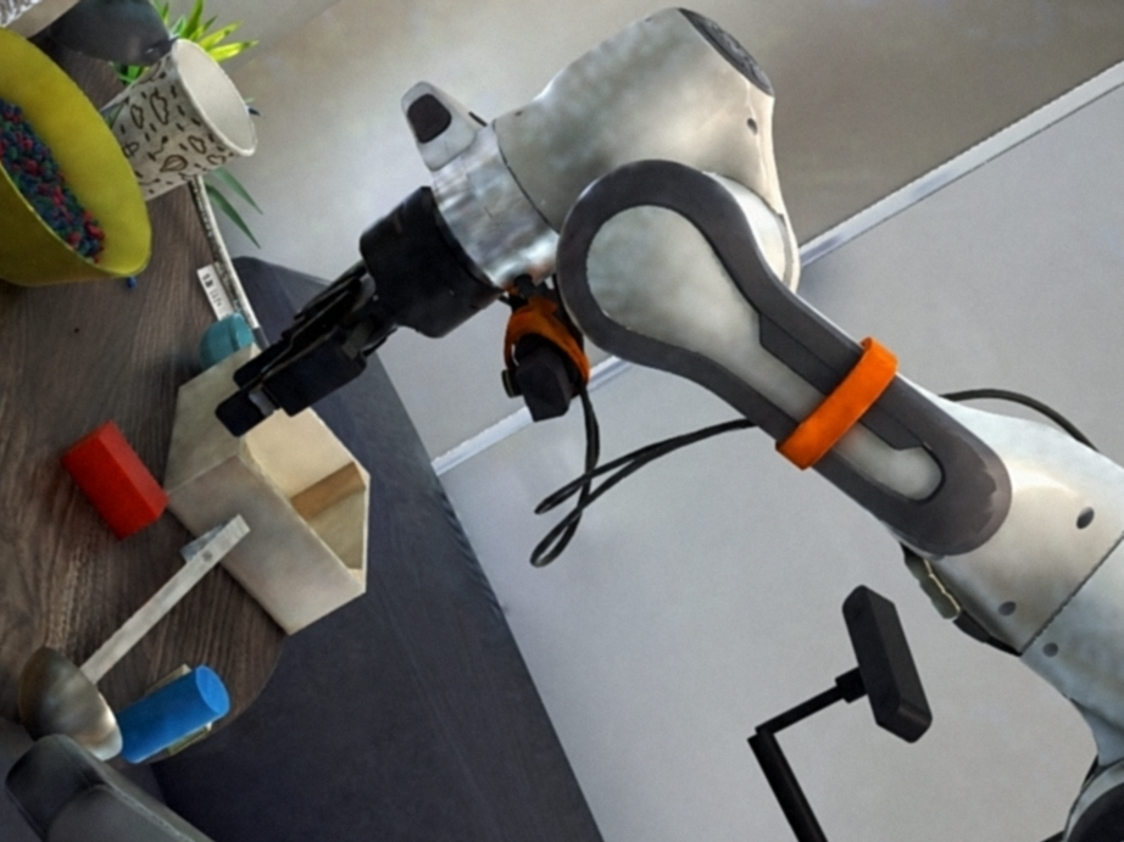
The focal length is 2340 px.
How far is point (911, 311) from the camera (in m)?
2.601
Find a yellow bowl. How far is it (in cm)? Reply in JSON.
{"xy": [7, 66], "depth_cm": 144.5}
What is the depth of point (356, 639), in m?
2.561
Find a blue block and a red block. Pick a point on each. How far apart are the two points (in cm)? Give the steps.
Blue block: pixel (140, 736), depth ≈ 124.6 cm
Red block: pixel (100, 481), depth ≈ 135.8 cm
Difference in the image plane ≈ 14.1 cm
Depth difference = 135.8 − 124.6 = 11.2 cm
Distance = √(difference in the image plane² + depth difference²) = √(14.1² + 11.2²) = 18.0 cm
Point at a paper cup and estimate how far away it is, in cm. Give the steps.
Location: (177, 112)
Edge pixels: (149, 67), (204, 172)
Size in pixels = √((204 − 149)² + (172 − 67)²) = 119 px
True size ≈ 7.7 cm
Distance from the camera = focal length × true size / size in pixels = 2340 × 7.7 / 119 = 151.4 cm
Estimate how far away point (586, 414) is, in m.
1.293
